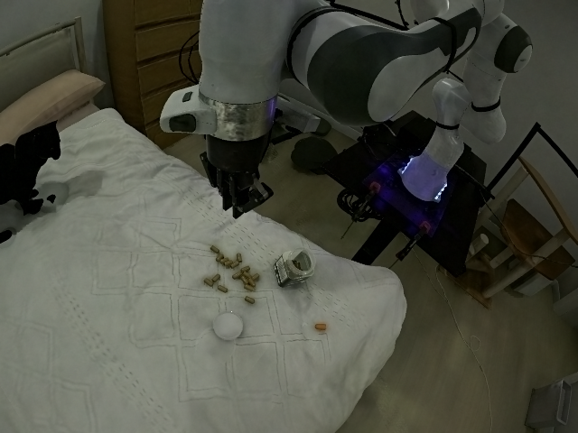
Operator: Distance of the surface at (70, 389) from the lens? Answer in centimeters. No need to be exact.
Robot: Roughly 34 cm
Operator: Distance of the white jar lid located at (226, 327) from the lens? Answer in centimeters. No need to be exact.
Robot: Roughly 53 cm
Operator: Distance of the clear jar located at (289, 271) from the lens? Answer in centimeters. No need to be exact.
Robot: Roughly 59 cm
